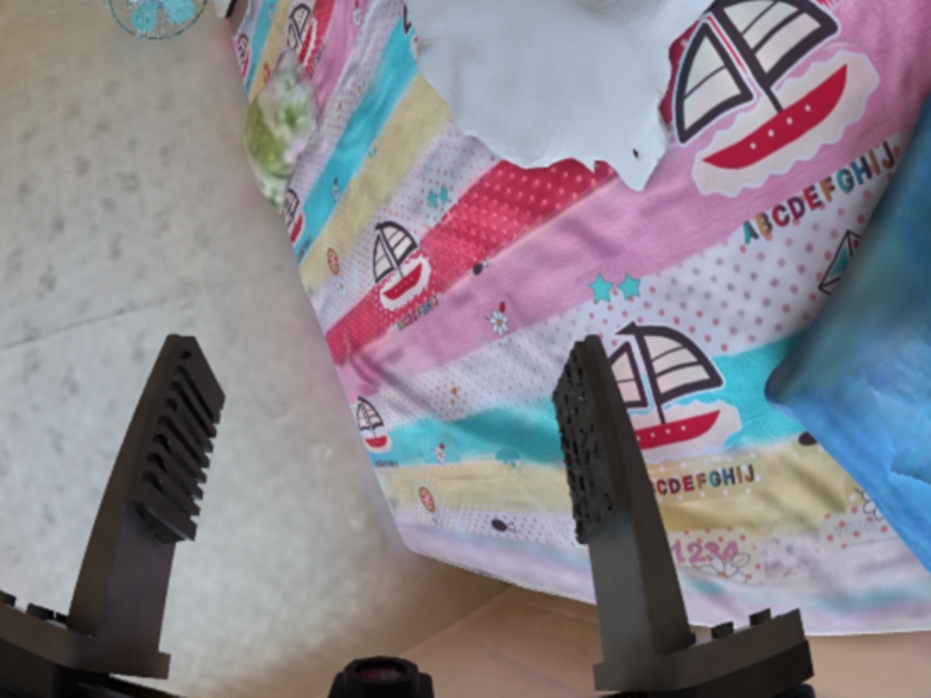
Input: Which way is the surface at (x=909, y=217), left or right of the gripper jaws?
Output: Should be right.
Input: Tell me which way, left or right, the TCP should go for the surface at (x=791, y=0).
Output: Right.
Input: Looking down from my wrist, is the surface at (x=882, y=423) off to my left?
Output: No
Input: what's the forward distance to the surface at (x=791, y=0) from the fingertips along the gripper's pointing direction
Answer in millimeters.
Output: Roughly 261 millimeters.
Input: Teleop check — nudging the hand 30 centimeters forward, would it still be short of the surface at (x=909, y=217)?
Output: No
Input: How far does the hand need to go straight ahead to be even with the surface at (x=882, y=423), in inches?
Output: Approx. 0.8 inches.
